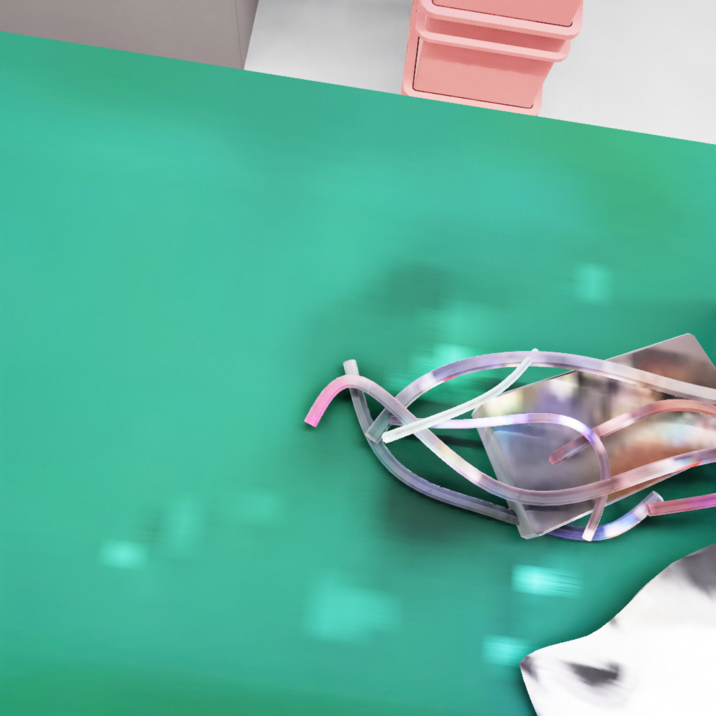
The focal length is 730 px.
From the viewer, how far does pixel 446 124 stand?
384 millimetres

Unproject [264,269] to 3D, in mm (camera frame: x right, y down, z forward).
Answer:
(-45, -42, 350)

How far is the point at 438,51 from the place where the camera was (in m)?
1.010

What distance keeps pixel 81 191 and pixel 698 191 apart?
0.313m

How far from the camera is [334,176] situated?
1.209ft

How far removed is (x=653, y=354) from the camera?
32.8 centimetres

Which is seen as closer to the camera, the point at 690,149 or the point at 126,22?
the point at 690,149

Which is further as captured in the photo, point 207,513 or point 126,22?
point 126,22

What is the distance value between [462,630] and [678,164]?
0.861ft

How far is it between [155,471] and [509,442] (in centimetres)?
15.2

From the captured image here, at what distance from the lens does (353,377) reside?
0.320m

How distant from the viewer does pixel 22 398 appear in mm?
322

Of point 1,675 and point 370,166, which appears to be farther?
point 370,166

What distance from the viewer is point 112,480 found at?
314mm

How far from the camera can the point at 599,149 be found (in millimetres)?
386

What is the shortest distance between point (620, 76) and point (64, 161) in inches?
48.57

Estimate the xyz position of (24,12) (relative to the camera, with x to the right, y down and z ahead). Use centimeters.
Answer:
(-54.6, -56.5, 120.1)
